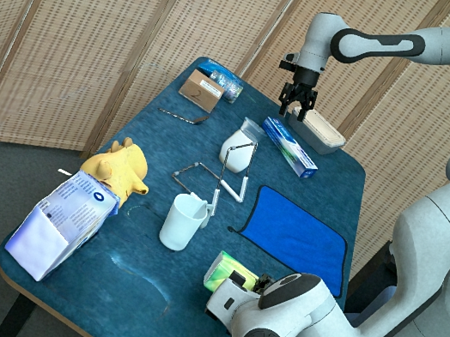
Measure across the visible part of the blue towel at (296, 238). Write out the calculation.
Physical size ≈ 29.1 cm
Edges: (251, 210), (344, 268)
Size in pixels = √((344 − 251)² + (268 − 210)²) = 110 px
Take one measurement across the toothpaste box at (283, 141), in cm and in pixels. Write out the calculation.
Physical size ≈ 23.9 cm
Edges: (265, 119), (311, 176)
Size in pixels = √((311 − 265)² + (176 − 119)²) = 73 px
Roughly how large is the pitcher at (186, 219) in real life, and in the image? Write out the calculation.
Physical size ≈ 12.4 cm
Edges: (173, 250), (196, 198)
Size in pixels = √((196 − 173)² + (250 − 198)²) = 57 px
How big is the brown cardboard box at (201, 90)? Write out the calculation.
Physical size ≈ 11.1 cm
Edges: (186, 80), (217, 101)
Size in pixels = √((217 − 186)² + (101 − 80)²) = 37 px
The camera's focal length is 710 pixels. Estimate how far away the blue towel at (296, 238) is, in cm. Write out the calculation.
Depth = focal length × physical size / size in pixels = 710 × 29.1 / 110 = 187.8 cm
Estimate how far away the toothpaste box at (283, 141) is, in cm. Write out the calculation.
Depth = focal length × physical size / size in pixels = 710 × 23.9 / 73 = 232.5 cm
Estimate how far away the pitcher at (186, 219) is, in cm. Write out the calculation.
Depth = focal length × physical size / size in pixels = 710 × 12.4 / 57 = 154.5 cm
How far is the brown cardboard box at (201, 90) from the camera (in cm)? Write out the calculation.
Depth = focal length × physical size / size in pixels = 710 × 11.1 / 37 = 213.0 cm
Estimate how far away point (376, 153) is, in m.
2.905
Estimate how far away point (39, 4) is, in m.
2.364
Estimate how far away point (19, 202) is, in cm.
256.6
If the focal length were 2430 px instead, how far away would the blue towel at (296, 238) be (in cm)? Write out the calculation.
Depth = focal length × physical size / size in pixels = 2430 × 29.1 / 110 = 642.8 cm
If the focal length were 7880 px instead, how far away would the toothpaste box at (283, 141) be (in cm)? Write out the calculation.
Depth = focal length × physical size / size in pixels = 7880 × 23.9 / 73 = 2579.9 cm
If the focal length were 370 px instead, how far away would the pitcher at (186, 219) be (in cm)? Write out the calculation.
Depth = focal length × physical size / size in pixels = 370 × 12.4 / 57 = 80.5 cm
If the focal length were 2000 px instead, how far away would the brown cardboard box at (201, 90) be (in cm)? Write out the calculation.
Depth = focal length × physical size / size in pixels = 2000 × 11.1 / 37 = 600.0 cm
